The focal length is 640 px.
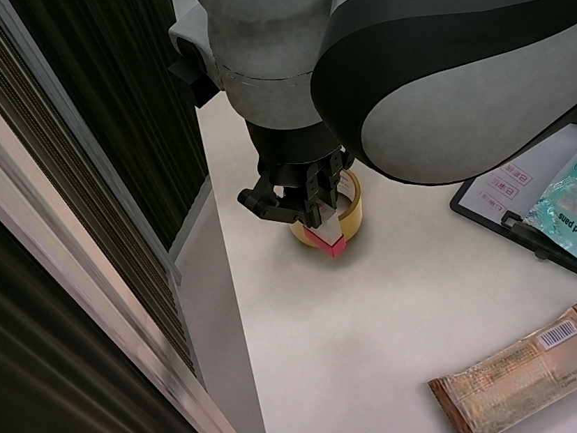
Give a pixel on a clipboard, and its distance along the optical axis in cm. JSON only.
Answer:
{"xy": [539, 242], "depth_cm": 68.2}

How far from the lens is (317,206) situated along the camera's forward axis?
52.9 cm

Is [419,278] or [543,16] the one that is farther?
[419,278]

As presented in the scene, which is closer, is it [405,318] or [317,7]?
[317,7]

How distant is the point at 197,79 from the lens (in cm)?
42.8

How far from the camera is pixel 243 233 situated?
0.749 metres

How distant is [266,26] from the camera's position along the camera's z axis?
1.061ft

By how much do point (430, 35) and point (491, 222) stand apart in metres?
0.523

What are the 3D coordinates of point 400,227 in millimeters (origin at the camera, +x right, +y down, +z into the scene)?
(127, 13, 727)

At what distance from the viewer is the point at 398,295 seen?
2.242ft

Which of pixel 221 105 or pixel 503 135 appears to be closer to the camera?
pixel 503 135

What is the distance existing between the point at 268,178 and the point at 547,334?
0.330 meters

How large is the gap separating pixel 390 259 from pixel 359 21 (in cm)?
49.2

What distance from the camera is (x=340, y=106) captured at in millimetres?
255

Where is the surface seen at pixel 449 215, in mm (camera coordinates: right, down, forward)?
(183, -2, 728)

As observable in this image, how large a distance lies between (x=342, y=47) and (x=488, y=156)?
0.073 m

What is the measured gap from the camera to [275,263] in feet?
2.372

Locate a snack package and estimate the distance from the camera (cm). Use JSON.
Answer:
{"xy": [476, 390], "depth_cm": 59.0}

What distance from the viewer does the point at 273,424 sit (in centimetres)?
62.7
